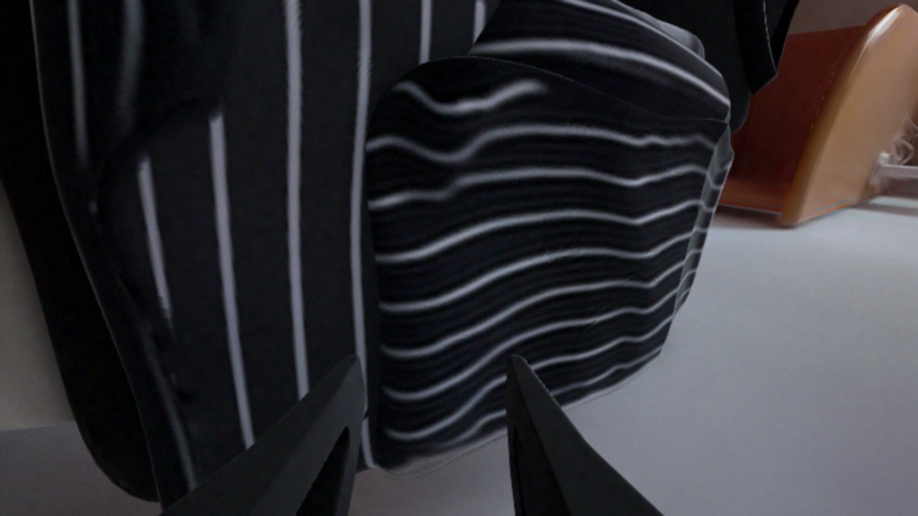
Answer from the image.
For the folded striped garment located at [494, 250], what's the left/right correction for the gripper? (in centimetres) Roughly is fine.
2 cm to the right.
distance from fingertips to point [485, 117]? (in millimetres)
73 mm.
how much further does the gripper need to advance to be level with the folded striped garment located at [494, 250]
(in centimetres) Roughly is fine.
5 cm.
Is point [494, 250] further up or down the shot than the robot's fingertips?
Up.
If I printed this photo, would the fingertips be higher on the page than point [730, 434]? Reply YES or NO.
YES.
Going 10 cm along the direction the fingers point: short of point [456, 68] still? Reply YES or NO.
NO.
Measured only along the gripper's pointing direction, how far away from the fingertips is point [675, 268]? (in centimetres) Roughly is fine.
12 cm.
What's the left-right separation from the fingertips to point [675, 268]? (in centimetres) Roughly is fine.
12 cm to the right.
